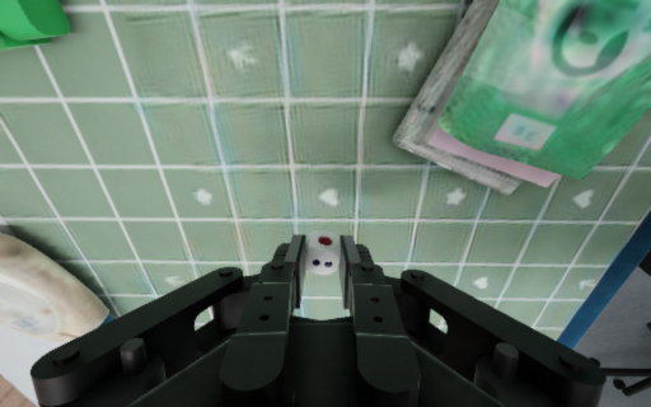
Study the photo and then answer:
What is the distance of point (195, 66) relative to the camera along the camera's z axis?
0.579ft

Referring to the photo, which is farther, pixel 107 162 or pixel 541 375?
pixel 107 162

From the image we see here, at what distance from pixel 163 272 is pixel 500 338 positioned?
0.924ft

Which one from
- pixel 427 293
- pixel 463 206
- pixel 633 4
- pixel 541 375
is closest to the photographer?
pixel 541 375

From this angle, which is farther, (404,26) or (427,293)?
(404,26)

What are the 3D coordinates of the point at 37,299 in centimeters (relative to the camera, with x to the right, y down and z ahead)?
(-23.6, 7.9, 23.8)

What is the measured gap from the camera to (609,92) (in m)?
0.145

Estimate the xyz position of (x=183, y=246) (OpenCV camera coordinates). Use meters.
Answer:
(-0.124, 0.037, 0.255)

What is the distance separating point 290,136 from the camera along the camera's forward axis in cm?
20.0

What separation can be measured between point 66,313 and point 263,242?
0.182 meters

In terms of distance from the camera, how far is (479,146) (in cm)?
16.5

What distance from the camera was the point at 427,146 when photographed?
0.194m

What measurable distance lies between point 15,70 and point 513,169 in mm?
320

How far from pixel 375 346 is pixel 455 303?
4.3 cm

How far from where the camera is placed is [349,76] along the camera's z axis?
179 millimetres

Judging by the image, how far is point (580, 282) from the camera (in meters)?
0.276

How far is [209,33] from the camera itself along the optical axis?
167mm

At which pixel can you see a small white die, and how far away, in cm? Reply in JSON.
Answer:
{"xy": [319, 244], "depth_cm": 14.9}
